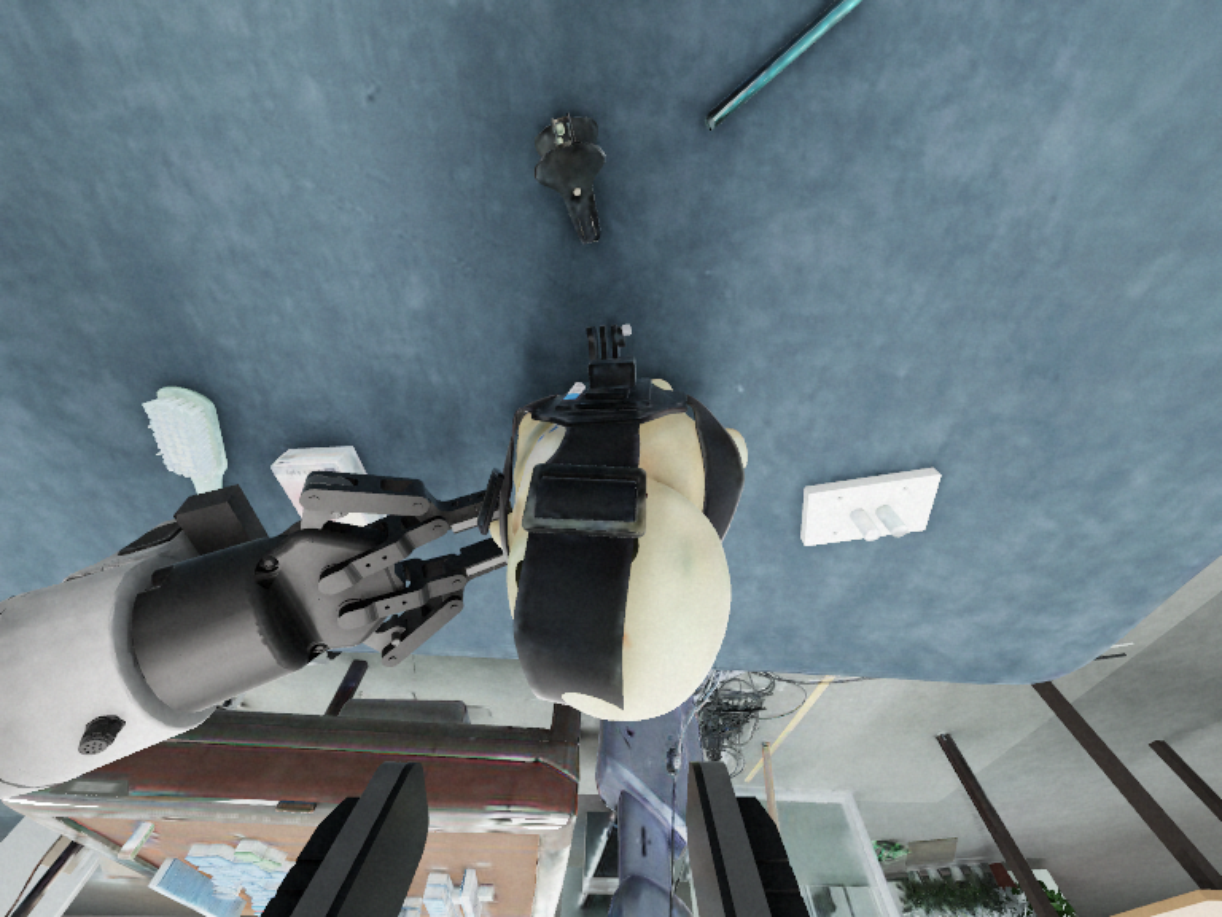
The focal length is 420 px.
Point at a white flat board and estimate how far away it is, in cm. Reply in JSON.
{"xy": [834, 503], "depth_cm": 33.9}
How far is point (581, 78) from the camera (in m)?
0.203
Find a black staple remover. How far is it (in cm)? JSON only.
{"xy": [562, 167], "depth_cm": 19.5}
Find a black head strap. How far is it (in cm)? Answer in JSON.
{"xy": [578, 634], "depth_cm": 12.5}
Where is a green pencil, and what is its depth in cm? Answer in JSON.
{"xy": [791, 50], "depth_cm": 19.2}
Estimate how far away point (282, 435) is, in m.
0.315
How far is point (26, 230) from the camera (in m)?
0.239
